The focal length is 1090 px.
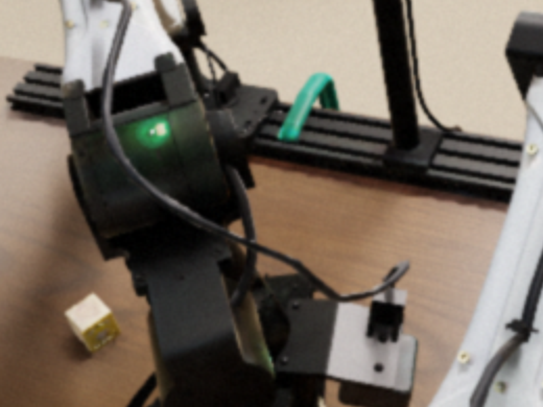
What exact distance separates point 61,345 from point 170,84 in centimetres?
43.6

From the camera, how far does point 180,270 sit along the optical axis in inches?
21.26

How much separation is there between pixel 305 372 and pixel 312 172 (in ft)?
1.328

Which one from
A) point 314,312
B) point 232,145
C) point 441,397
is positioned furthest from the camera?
point 314,312

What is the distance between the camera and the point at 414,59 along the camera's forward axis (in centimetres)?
90.2

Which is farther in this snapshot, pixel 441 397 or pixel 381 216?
pixel 381 216

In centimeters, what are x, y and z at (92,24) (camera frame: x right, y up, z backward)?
(-9.3, 9.3, -56.5)

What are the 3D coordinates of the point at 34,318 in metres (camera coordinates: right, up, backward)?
(-0.206, -0.100, -0.948)

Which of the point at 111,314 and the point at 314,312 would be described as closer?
the point at 314,312

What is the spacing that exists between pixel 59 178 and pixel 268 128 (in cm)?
21.5

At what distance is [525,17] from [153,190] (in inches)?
7.14

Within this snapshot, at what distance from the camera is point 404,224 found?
0.934 metres

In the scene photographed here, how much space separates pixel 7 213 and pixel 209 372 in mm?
585

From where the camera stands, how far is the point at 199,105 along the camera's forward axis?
0.535 metres

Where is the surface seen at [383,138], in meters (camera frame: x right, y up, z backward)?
(0.100, 0.058, -0.985)

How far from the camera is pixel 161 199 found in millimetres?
430

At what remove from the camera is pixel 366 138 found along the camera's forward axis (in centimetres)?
99.6

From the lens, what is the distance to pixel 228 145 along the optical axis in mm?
539

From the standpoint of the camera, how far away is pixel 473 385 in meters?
0.426

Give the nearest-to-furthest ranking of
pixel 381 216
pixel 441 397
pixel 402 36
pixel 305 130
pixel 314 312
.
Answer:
pixel 441 397, pixel 314 312, pixel 402 36, pixel 381 216, pixel 305 130

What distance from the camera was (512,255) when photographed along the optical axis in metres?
0.442

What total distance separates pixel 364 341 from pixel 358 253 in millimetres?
298
